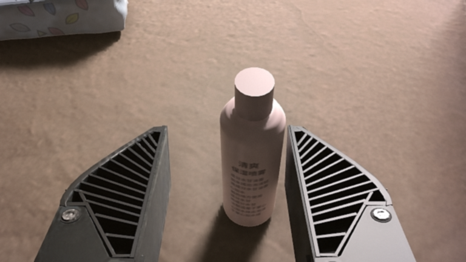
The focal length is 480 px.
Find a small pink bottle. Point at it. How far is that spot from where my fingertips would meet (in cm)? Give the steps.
Where the fingertips would meet: pixel (243, 151), depth ≈ 17.2 cm
Small pink bottle: pixel (251, 106), depth ≈ 13.6 cm
Ahead = object depth − fingertip depth = 13.6 − 17.2 = -3.6 cm
Right of the fingertips ≈ 0.1 cm
Down from the fingertips ≈ -1.4 cm
Distance = √(ahead² + right² + down²) = √((-3.6)² + 0.1² + (-1.4)²) = 3.9 cm
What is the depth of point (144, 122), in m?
0.221
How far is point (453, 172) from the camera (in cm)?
20.4
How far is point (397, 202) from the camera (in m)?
0.195
